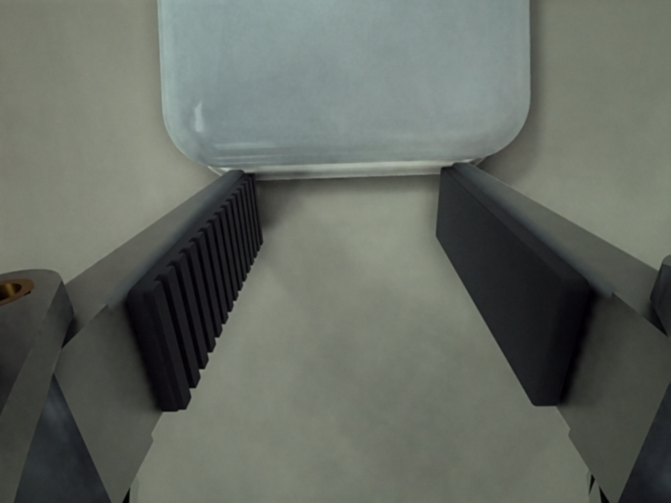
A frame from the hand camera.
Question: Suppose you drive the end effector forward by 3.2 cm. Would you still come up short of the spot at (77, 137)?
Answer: no

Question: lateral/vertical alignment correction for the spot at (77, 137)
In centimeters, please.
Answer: left: 8.3 cm / up: 1.5 cm

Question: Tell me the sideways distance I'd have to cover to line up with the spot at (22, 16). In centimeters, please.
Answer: left: 10.0 cm

